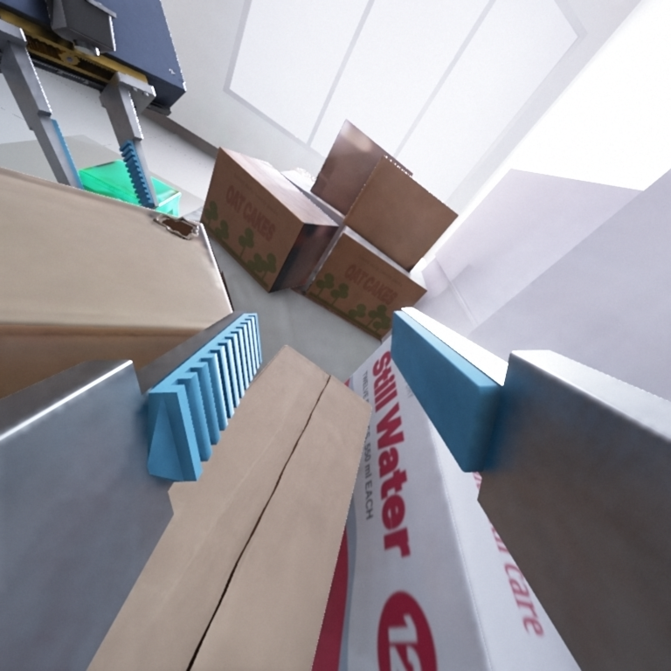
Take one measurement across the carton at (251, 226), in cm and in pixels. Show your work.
Real size ≈ 20.2 cm
Edge pixels: (228, 253), (290, 183)
Size in the image = √((290 - 228)² + (253 - 183)²) = 94 px
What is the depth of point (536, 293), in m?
0.292
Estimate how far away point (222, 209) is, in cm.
53.5
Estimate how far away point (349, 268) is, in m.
0.568
